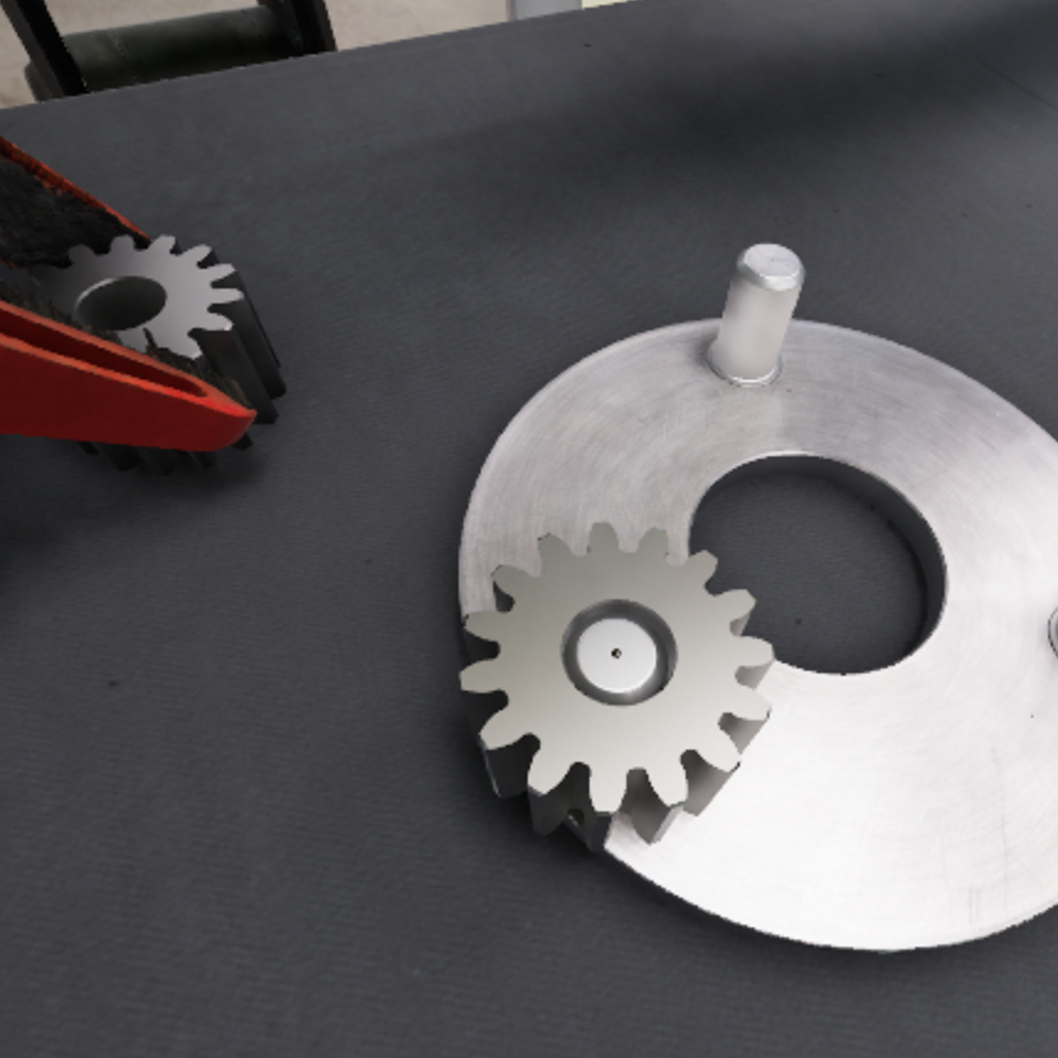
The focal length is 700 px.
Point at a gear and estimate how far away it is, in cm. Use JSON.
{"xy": [713, 686], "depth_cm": 9.1}
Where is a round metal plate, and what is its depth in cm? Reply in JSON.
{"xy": [992, 736], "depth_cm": 11.9}
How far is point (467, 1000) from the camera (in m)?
0.100
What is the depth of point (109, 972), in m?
0.098
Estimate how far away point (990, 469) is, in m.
0.151
